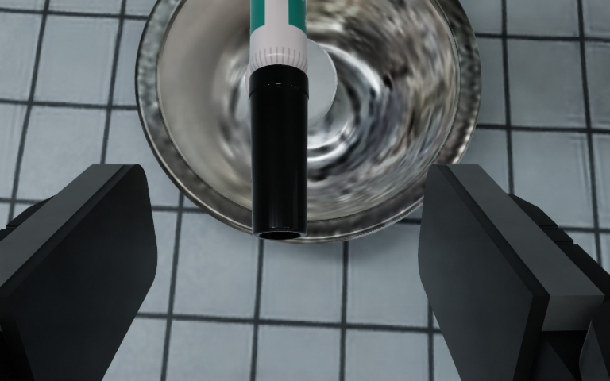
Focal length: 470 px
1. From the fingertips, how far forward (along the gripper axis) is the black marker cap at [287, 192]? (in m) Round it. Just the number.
0.04
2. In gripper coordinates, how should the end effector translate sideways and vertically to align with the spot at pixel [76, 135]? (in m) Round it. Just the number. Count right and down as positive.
(-0.11, 0.03)
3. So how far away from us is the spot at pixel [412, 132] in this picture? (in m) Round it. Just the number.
0.21
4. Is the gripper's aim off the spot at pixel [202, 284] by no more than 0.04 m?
no
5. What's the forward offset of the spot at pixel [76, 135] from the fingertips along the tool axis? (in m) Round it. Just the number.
0.15
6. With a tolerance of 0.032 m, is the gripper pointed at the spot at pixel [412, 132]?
no
